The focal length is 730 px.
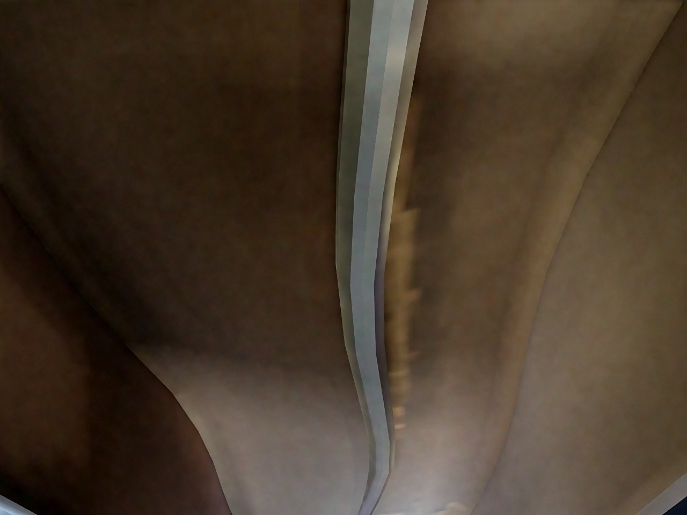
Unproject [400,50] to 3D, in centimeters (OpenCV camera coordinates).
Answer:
(0.3, -1.2, 4.2)

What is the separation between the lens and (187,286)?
0.245 ft

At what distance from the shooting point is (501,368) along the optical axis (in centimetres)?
9.4

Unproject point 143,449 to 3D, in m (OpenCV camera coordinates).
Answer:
(-0.023, 0.022, 0.085)

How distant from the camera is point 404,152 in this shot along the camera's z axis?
0.057 meters

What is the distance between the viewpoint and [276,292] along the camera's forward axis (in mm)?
72

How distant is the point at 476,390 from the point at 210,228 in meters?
0.049

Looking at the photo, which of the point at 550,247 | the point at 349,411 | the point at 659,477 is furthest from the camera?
the point at 349,411

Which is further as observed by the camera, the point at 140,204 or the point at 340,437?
the point at 340,437

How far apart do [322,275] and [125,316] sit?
1.15 inches

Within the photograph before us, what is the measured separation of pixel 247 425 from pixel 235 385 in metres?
0.016

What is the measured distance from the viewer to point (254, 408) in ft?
0.337

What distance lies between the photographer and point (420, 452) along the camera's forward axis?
0.364 ft

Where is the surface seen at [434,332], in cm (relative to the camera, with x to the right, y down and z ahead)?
(1.0, 0.9, 8.3)

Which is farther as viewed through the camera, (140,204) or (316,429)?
(316,429)

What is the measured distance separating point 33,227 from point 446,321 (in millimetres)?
44

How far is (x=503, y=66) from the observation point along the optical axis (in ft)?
0.167

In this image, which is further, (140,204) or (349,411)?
(349,411)

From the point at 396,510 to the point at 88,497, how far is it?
3.20 inches

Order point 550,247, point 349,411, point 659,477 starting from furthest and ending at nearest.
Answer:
1. point 349,411
2. point 550,247
3. point 659,477

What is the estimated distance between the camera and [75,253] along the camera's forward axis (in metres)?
0.074

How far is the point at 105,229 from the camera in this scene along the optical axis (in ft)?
0.228
